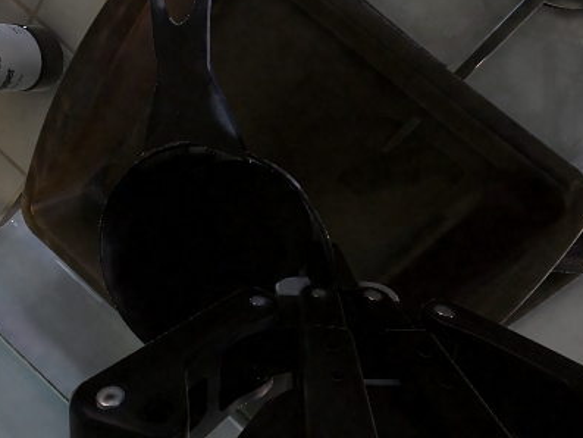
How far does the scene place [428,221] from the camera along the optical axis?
246mm

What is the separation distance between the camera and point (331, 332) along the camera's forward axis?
4.14 inches

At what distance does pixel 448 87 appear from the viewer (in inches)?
6.84

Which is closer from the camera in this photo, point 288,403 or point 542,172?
point 288,403

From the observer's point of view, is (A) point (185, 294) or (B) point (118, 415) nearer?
(B) point (118, 415)

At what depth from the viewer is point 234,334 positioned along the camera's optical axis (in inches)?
4.32

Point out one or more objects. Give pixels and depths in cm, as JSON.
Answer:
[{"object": "black container", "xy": [254, 213], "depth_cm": 19.7}]

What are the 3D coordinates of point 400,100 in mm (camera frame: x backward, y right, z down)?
(-225, 56, -65)

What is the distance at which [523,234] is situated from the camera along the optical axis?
0.198 metres

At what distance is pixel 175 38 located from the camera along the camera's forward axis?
0.133m

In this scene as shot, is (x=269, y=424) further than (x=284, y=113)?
No

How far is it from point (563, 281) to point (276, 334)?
21.5cm

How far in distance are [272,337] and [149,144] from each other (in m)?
0.080

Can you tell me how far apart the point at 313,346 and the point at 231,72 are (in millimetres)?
179

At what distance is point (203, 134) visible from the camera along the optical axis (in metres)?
0.143

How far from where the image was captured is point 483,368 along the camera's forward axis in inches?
5.05

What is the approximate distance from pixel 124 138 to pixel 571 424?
9.68 inches

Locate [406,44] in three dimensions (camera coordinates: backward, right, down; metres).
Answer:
(-0.171, 0.046, -0.073)
